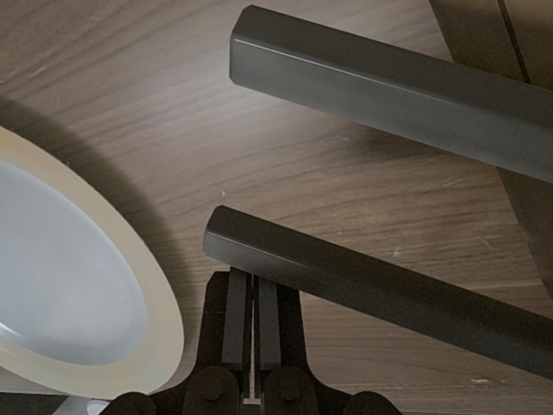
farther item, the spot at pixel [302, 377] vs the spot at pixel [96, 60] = the spot at pixel [96, 60]
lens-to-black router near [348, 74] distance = 2.9 in
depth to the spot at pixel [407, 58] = 3.0 in
